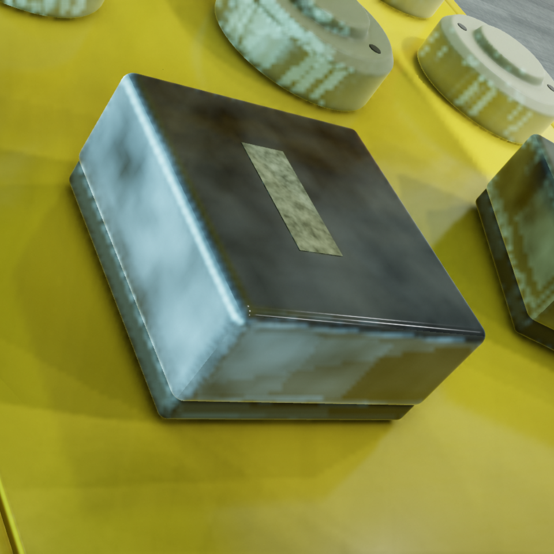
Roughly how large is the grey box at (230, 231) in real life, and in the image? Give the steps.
Actual size ~ 12.6 cm
Edge pixels: (128, 73), (352, 419)
Size in pixels = sqrt((352 - 128)**2 + (419 - 73)**2) = 412 px
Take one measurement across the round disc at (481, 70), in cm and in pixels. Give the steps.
Actual size ~ 8.9 cm
Edge pixels: (431, 30), (550, 125)
Size in pixels = sqrt((550 - 431)**2 + (125 - 30)**2) = 152 px
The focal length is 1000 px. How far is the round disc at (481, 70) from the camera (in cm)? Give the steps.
Depth = focal length * actual size / size in pixels = 1000 * 8.9 / 152 = 58.6 cm
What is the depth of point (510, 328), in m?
0.428
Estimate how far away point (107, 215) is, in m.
0.305
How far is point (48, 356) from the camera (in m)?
0.272
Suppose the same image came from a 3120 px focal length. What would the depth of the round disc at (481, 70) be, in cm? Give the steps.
Depth = focal length * actual size / size in pixels = 3120 * 8.9 / 152 = 182.7 cm
